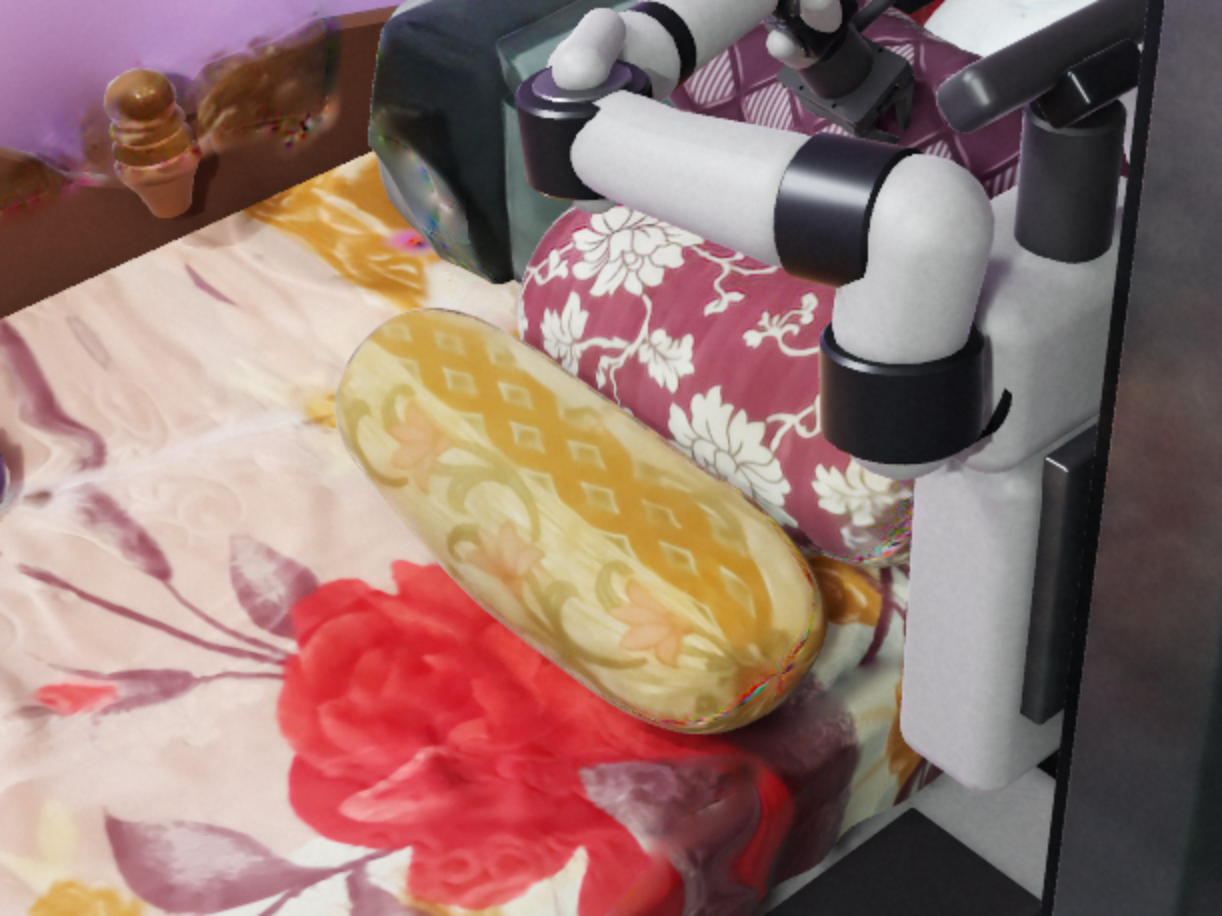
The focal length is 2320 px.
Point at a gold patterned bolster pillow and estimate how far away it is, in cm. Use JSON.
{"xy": [471, 455], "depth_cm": 185.1}
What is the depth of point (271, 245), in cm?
234.9
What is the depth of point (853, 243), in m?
1.298
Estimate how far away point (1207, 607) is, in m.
1.387
